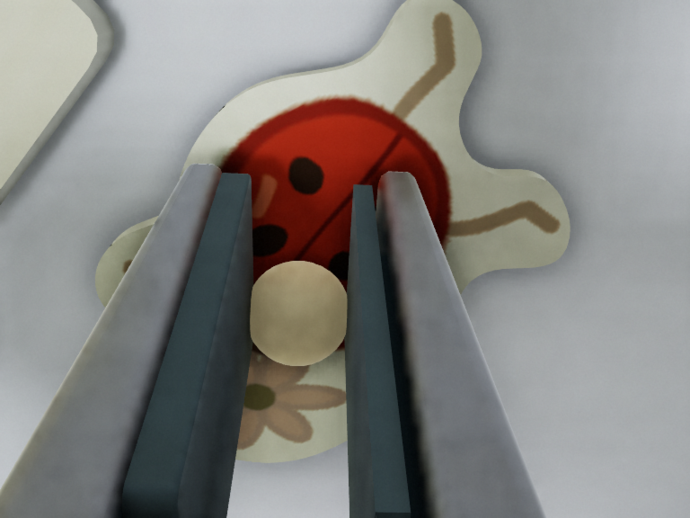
How long would a straight line from pixel x=99, y=281 to pixel x=356, y=230 be, in centimetres? Reply in plain English.
=> The distance separating pixel x=99, y=281 and pixel x=356, y=230 is roughly 3.9 centimetres.
Measure pixel x=254, y=150 to pixel x=456, y=31, straight line. (Unit: centimetres) Reply in plain English.
=> Pixel x=456, y=31 lies at a distance from pixel x=254, y=150 of about 2.7 centimetres.
Depth of pixel x=356, y=230 from the viewer, in centimetres? Reply in plain English.
=> From the viewpoint of this photo, pixel x=356, y=230 is 6.6 centimetres away.
